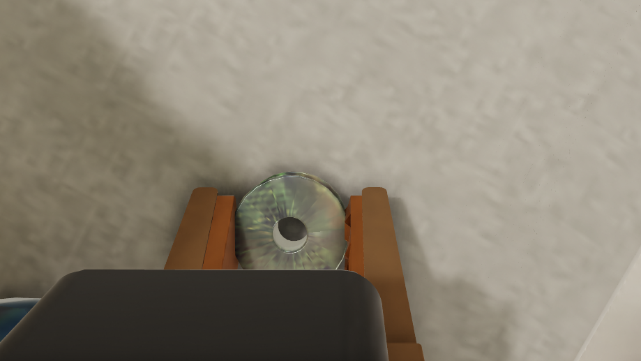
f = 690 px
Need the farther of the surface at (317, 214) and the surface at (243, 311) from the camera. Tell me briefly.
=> The surface at (317, 214), by depth.
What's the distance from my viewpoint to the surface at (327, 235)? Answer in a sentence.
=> I'd say 12.0 cm.
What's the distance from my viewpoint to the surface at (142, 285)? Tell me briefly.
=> Roughly 4.7 cm from the viewpoint.
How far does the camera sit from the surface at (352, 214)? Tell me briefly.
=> 11.7 cm, roughly.
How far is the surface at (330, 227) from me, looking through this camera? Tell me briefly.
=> Depth: 12.0 cm.
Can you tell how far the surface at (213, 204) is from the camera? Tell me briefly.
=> Depth: 11.8 cm.
